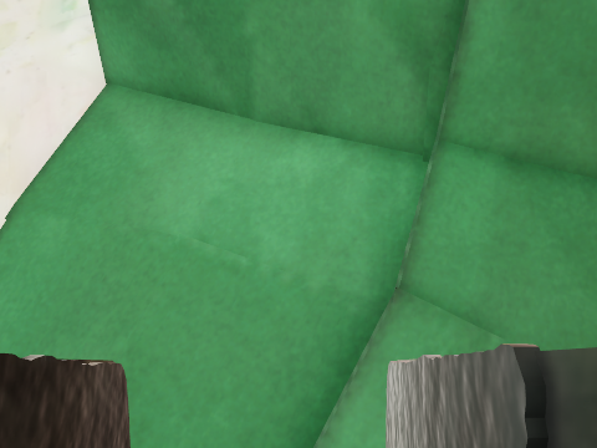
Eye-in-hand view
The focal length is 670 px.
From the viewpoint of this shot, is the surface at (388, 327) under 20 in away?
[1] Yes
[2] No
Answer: 1
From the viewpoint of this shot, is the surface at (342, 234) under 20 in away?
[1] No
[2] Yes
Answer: 2
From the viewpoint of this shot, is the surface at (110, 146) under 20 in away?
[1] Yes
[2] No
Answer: 1
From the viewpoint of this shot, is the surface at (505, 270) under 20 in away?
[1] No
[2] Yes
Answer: 2
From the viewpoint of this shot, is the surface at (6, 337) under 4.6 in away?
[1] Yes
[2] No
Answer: 2
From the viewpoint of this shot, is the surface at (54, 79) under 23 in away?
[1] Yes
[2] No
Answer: 1
